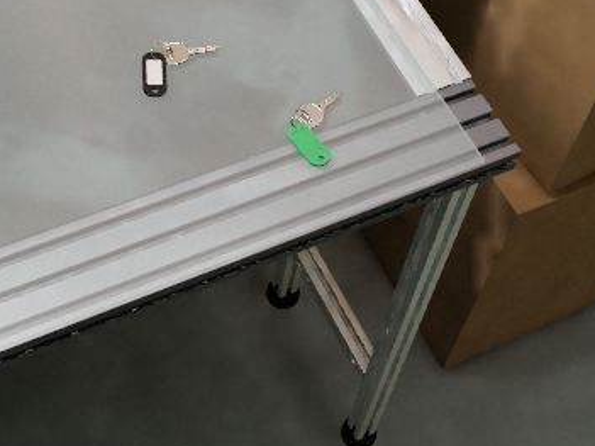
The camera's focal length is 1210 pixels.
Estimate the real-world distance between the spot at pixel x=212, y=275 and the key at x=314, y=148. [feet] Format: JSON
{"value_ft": 0.5}

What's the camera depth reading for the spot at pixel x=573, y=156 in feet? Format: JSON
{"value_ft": 4.6}

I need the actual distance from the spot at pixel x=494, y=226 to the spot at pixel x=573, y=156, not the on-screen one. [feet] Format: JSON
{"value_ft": 0.5}

